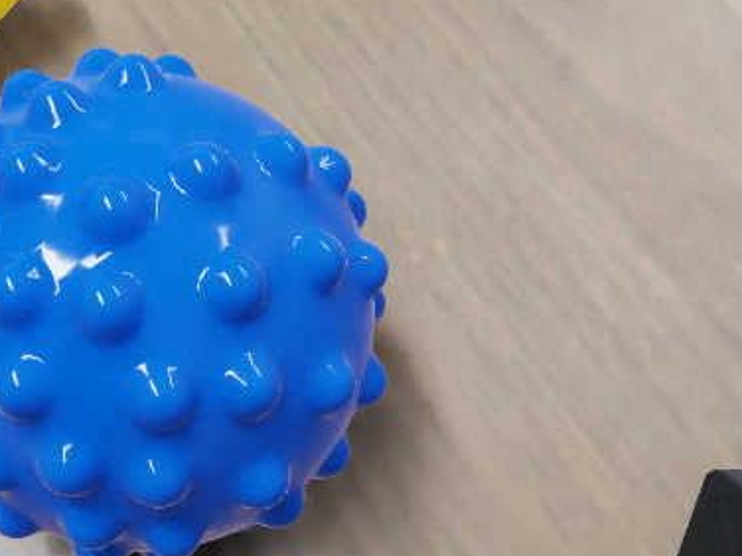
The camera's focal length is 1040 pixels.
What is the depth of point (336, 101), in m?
0.176
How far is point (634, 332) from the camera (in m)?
0.163
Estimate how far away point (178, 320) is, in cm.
10.3
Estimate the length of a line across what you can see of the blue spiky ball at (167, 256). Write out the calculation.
True span ≈ 5.7 cm
Opposite edges: (2, 535), (257, 106)
Span in the image = √((257 − 2)² + (535 − 106)²) = 499 px
